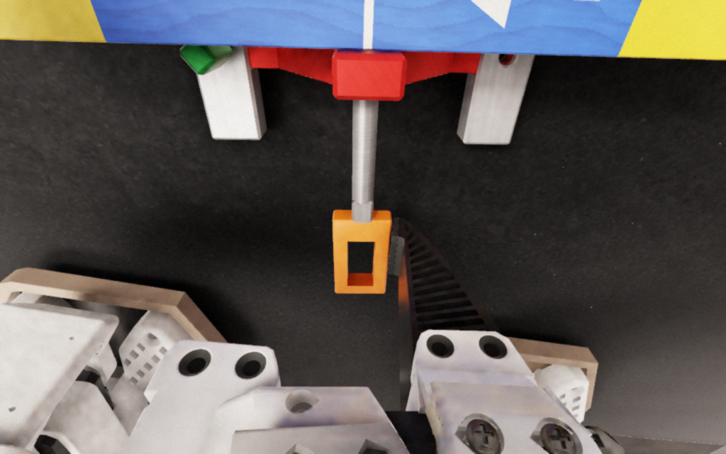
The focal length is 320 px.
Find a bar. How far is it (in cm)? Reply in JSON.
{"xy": [505, 86], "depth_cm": 11.0}
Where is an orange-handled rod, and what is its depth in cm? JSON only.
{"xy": [370, 225], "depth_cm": 10.9}
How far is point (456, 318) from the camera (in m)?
0.07
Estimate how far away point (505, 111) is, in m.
0.11
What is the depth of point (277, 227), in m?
0.15
